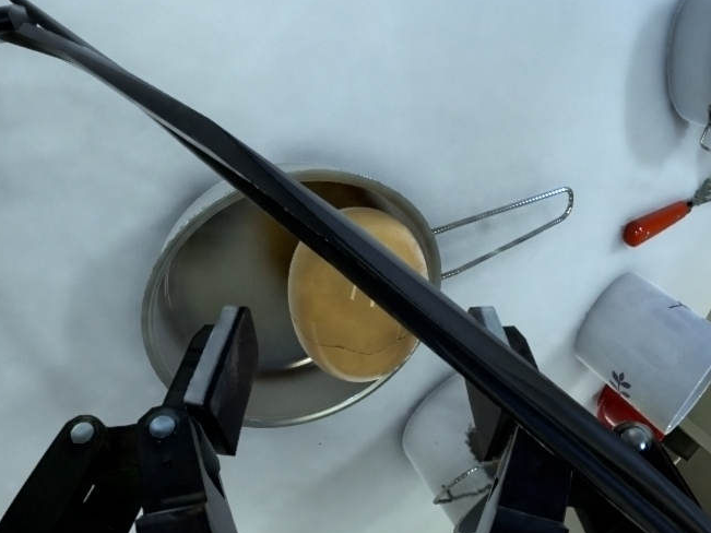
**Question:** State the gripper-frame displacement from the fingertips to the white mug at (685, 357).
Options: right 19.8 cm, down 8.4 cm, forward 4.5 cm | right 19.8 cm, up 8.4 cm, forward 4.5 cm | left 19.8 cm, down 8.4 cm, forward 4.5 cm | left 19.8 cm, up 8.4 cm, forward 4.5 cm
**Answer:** right 19.8 cm, down 8.4 cm, forward 4.5 cm

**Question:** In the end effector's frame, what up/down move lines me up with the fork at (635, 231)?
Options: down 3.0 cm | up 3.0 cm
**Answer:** down 3.0 cm

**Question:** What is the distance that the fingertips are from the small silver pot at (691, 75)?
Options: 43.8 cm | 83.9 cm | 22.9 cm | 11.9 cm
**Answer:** 22.9 cm

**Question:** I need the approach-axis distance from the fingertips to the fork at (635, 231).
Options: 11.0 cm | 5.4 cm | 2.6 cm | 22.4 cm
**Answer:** 11.0 cm

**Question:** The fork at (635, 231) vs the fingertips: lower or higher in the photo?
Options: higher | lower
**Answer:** higher

